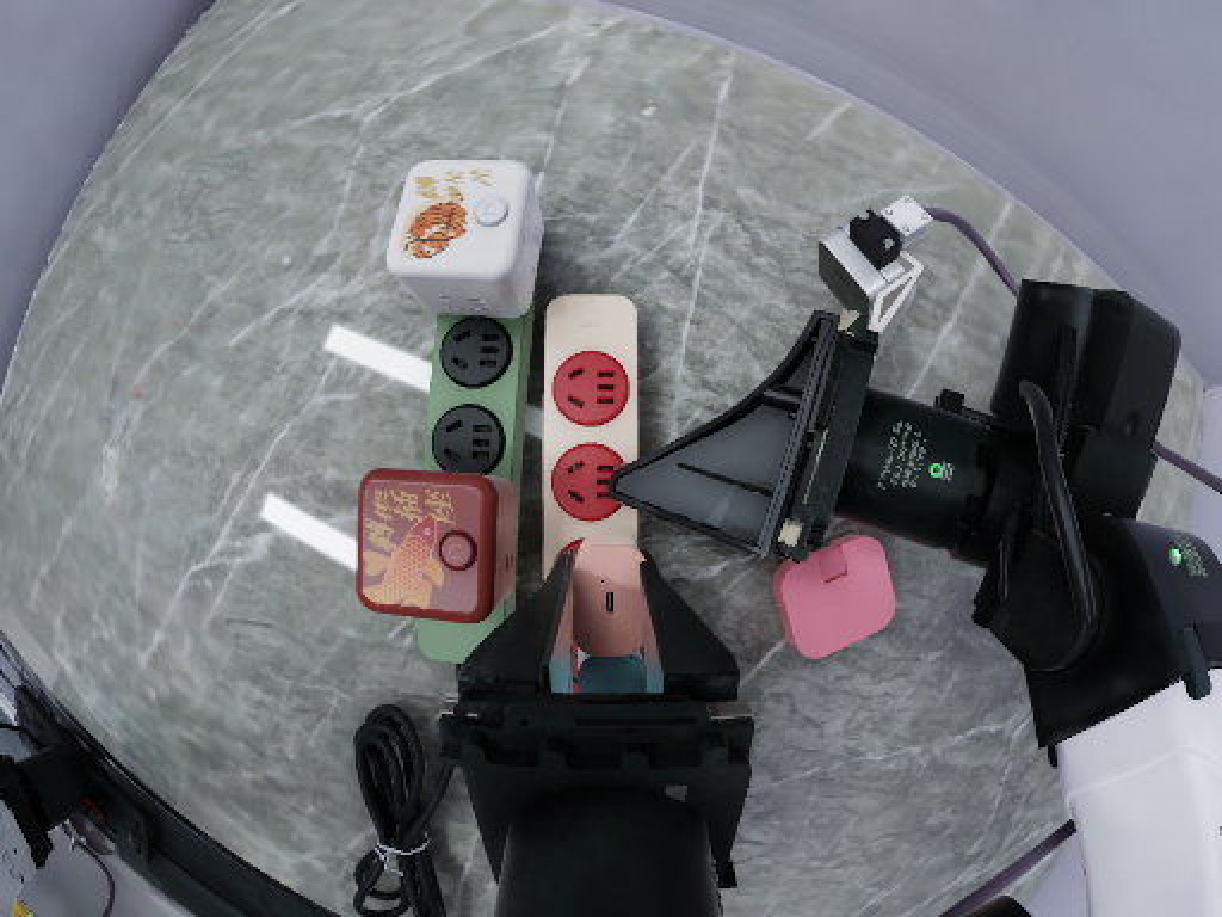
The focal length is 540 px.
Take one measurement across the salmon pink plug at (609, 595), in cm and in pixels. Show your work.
True span ≈ 4.8 cm
Edge pixels: (609, 534), (609, 656)
Span in pixels = 656 - 534 = 122 px
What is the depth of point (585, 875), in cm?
9.2
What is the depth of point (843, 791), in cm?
27.5
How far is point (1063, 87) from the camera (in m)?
0.210
